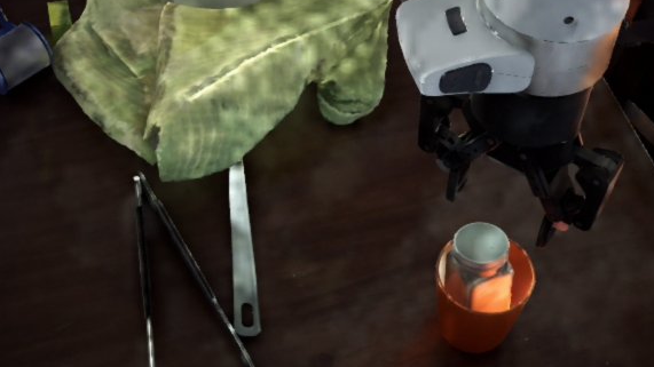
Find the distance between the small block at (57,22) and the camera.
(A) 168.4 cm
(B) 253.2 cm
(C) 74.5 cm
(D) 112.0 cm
D
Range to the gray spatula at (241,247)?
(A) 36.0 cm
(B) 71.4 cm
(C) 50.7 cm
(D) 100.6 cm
D
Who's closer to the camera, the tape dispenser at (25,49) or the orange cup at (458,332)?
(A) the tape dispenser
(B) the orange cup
B
